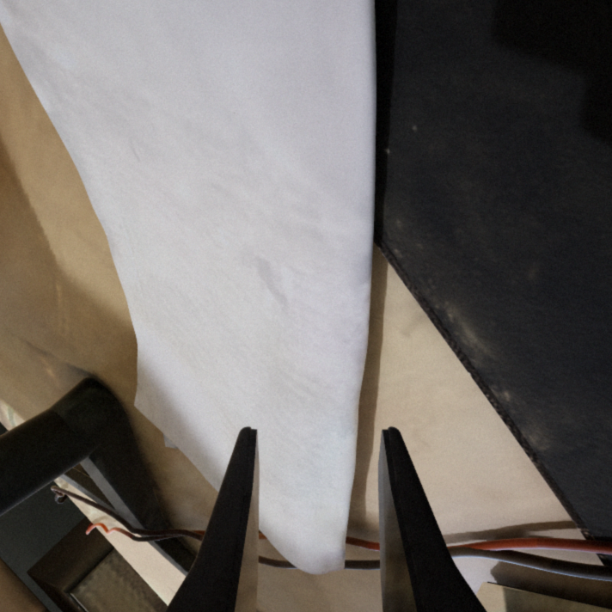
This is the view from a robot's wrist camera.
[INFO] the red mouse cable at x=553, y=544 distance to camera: 8.3 inches
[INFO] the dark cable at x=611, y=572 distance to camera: 7.8 inches
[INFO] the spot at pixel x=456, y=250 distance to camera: 6.5 inches
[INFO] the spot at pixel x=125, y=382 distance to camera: 15.7 inches
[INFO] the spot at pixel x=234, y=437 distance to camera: 11.3 inches
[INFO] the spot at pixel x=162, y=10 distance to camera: 6.2 inches
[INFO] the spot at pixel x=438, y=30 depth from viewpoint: 5.3 inches
